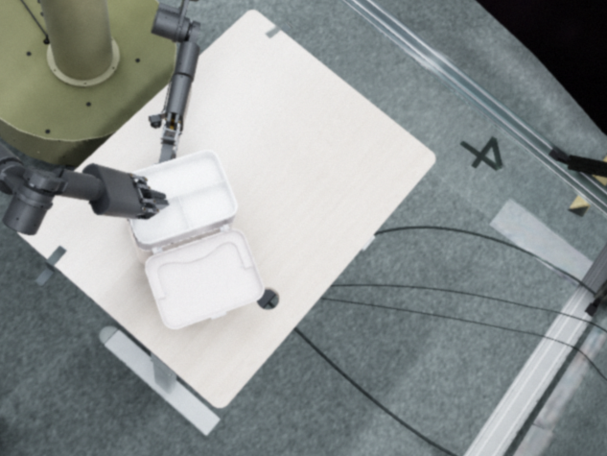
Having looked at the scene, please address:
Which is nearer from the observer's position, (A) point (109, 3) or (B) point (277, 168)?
(B) point (277, 168)

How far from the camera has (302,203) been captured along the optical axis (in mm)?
1868

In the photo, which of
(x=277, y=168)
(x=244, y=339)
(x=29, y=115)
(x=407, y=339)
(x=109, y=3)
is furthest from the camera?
(x=407, y=339)

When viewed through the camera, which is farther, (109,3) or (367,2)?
(367,2)

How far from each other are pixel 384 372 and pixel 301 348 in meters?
0.25

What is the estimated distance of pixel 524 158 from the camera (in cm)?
272.6

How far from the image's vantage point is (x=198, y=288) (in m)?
1.67

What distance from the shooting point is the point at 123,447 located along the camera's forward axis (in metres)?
2.22

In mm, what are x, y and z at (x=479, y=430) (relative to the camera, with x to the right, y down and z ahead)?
(517, 593, 2392)

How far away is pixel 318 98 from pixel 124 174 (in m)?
0.61

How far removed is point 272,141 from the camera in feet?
6.26

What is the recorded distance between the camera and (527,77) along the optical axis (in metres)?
2.84

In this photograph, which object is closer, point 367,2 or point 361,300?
point 361,300

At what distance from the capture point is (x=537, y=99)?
9.237 feet

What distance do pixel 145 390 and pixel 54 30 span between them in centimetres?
99.9

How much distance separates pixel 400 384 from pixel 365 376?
105 millimetres

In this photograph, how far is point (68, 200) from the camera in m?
1.78

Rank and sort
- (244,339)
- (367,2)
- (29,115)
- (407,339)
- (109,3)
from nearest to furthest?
(244,339)
(29,115)
(109,3)
(407,339)
(367,2)

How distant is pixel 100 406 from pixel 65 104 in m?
0.83

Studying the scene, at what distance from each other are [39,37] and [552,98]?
1.71 metres

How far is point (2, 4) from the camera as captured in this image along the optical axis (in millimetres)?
2219

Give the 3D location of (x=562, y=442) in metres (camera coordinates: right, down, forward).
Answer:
(0.767, 0.633, 2.419)

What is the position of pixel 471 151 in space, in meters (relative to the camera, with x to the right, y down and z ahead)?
(0.559, -0.255, 2.704)
